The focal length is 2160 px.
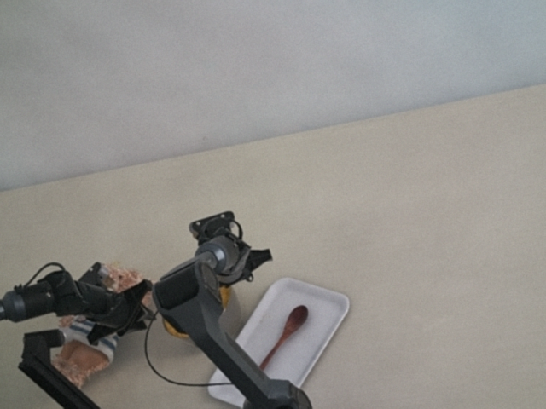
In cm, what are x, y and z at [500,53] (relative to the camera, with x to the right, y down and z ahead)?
(41.2, -27.4, 391.0)

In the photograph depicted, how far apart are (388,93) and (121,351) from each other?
708 millimetres

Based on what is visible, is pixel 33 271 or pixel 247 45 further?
pixel 33 271

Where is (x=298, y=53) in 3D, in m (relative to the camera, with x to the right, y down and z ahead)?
(0.047, -0.283, 4.031)

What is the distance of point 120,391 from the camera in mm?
4063

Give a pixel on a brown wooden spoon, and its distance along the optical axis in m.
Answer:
[301, 310], 3.916 m

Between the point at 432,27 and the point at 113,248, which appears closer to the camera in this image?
the point at 432,27

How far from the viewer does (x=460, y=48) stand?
3.922m

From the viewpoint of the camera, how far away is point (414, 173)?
157.18 inches

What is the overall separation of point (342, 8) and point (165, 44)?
1.266 feet

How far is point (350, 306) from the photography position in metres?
3.877

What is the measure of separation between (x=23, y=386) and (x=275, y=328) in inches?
22.91

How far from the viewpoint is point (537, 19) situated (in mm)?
3812

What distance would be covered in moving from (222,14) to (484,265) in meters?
0.685

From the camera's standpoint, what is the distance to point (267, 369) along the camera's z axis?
3887mm

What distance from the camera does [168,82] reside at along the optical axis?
4.189 metres

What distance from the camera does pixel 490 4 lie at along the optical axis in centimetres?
380.6

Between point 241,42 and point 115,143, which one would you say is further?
point 115,143
